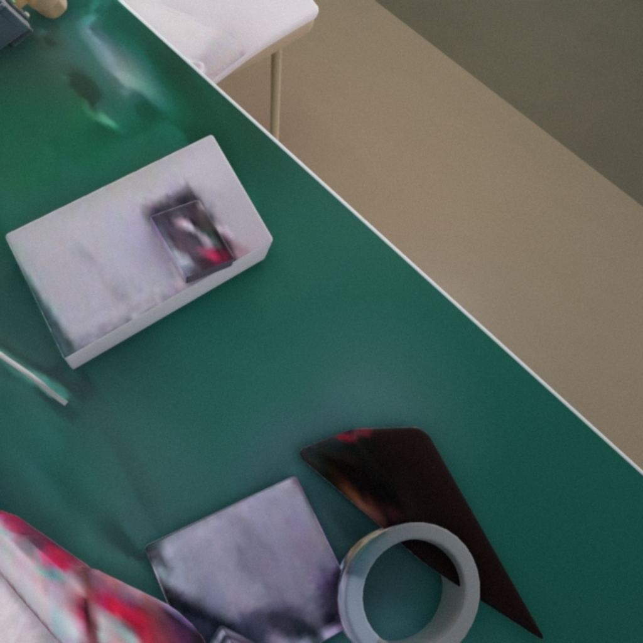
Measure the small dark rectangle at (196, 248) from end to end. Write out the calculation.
Actual span ≈ 6.3 cm
Endpoints: (173, 208), (211, 274)
Span in pixels = sqrt((211 - 173)^2 + (274 - 208)^2) = 76 px
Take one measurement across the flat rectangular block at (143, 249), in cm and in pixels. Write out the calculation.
Actual span ≈ 19.5 cm
Endpoints: (37, 303), (248, 197)
Span in pixels = sqrt((248 - 37)^2 + (303 - 197)^2) = 236 px
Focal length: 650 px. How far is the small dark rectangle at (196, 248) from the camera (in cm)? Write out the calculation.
Distance = focal length * actual span / span in pixels = 650 * 6.3 / 76 = 53.9 cm
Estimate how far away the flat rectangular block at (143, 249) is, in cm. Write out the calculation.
Distance = focal length * actual span / span in pixels = 650 * 19.5 / 236 = 53.7 cm
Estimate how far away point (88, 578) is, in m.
0.414
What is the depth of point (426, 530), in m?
0.507
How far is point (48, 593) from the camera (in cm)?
40.4
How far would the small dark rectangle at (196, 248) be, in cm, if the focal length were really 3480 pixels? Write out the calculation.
Distance = focal length * actual span / span in pixels = 3480 * 6.3 / 76 = 288.5 cm
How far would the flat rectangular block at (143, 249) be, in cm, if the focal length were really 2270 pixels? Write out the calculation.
Distance = focal length * actual span / span in pixels = 2270 * 19.5 / 236 = 187.6 cm
